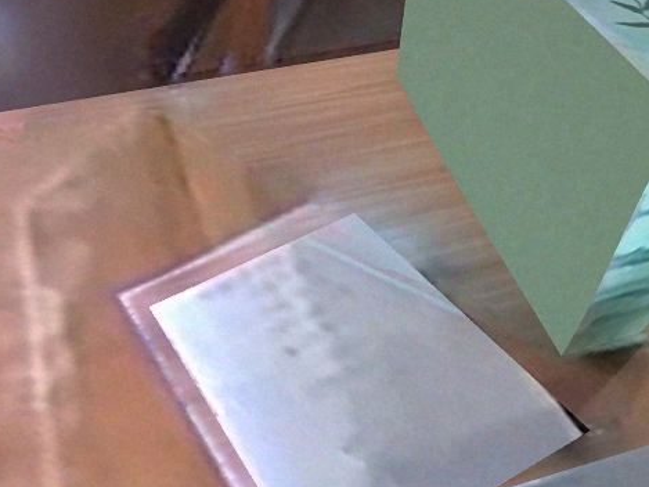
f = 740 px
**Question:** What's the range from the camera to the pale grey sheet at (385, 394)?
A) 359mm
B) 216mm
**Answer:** A

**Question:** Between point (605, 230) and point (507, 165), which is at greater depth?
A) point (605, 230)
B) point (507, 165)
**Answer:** B

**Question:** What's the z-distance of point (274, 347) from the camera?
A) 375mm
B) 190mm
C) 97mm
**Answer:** A

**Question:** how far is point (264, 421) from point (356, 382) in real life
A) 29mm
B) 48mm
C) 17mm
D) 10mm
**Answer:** B

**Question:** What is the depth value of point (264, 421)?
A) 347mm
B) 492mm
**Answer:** A

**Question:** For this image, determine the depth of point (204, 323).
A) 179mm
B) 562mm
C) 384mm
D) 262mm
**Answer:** C

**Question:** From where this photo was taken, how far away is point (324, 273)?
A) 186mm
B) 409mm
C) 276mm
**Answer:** B

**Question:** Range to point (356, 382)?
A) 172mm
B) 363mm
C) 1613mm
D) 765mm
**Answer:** B

